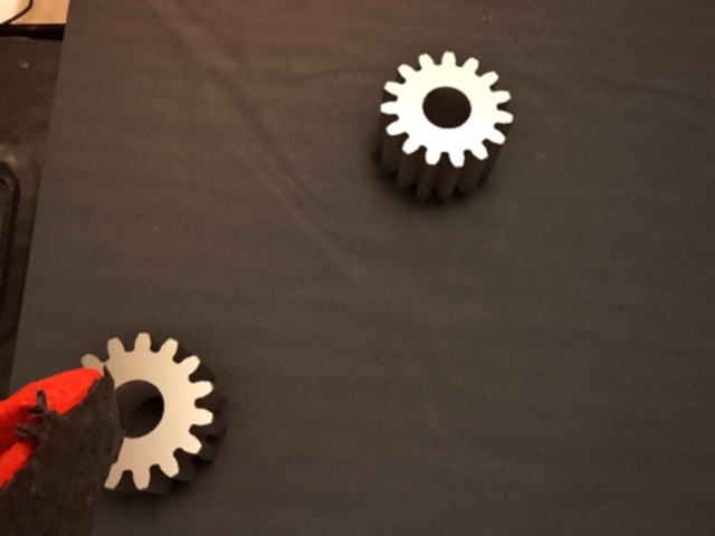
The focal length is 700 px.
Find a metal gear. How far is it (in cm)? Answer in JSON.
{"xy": [156, 366], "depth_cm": 19.2}
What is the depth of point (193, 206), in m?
0.237
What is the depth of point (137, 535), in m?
0.202
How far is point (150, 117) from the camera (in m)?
0.247
